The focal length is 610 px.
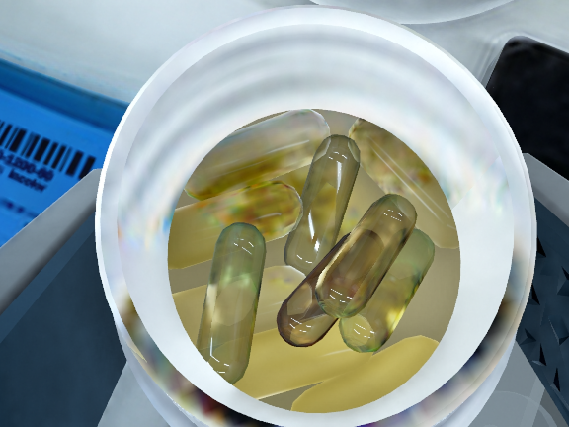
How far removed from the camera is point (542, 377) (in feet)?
0.228

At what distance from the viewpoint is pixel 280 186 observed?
7.7 cm

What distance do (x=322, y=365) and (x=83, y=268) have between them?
2.9 cm

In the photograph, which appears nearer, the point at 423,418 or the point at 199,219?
the point at 423,418

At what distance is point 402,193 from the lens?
0.076 metres

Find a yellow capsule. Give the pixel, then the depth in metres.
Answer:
(228, 283), 0.068 metres

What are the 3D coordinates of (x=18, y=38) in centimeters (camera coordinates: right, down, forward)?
(-9.5, -6.2, 21.7)

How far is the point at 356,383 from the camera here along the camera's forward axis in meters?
0.070

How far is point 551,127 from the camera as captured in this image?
7.14 inches

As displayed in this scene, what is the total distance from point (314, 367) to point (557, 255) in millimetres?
29

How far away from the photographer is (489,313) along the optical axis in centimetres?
5.0

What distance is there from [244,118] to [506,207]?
0.032 m

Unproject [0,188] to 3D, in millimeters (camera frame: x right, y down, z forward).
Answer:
(-88, -8, 190)

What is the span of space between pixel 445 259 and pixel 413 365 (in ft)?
0.052

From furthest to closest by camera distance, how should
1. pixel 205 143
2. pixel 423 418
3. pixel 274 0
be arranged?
pixel 274 0 → pixel 205 143 → pixel 423 418

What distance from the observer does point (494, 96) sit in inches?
7.26

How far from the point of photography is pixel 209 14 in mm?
216

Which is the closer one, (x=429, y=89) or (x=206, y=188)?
(x=429, y=89)
